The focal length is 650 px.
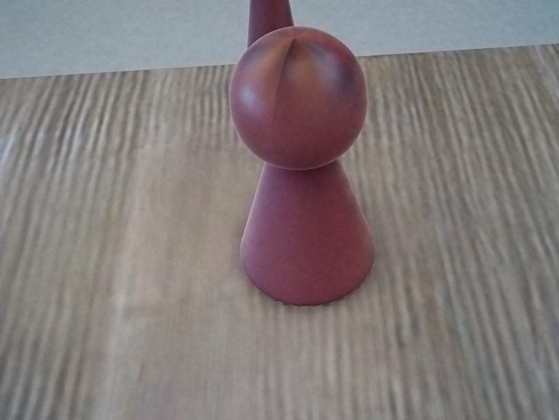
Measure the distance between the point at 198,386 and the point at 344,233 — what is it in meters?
0.054

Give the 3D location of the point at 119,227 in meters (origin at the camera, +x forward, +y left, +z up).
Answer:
(0.201, 0.050, -0.005)

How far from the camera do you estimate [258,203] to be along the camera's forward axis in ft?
0.557

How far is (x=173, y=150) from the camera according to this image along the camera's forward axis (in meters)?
0.223

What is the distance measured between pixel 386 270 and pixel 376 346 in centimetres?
2.5

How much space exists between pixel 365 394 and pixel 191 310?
5.2 centimetres

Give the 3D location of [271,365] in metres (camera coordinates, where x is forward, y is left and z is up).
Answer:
(0.167, 0.002, -0.040)

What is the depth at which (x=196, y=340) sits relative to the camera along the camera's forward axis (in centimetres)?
17.3

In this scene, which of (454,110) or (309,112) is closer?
(309,112)

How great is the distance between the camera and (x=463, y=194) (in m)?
0.201

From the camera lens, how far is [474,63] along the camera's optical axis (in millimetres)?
244

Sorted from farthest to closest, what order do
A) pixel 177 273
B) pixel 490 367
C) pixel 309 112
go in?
1. pixel 177 273
2. pixel 490 367
3. pixel 309 112

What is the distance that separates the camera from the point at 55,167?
0.221 meters

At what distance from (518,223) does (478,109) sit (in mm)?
52

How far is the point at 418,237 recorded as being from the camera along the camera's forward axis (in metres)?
0.191

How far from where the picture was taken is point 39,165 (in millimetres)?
222

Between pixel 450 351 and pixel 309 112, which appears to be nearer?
pixel 309 112

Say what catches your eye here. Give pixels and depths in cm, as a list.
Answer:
- red cone-shaped pawn [319,238]: 16.5 cm
